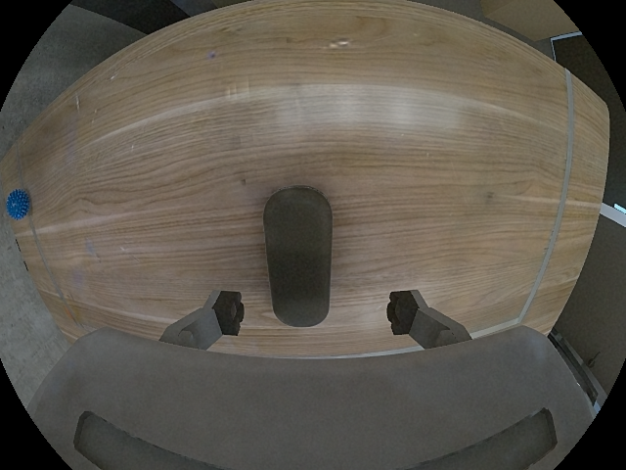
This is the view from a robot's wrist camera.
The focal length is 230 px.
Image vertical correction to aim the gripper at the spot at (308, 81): Up.
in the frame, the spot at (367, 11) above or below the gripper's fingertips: Above.
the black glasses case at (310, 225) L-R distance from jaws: Left: 4 millimeters.
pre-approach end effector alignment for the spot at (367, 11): Right: 51 millimeters, then up: 220 millimeters.
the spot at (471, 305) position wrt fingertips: Right: 239 millimeters, then down: 131 millimeters, then forward: 123 millimeters.
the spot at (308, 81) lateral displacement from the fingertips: Left: 5 millimeters.
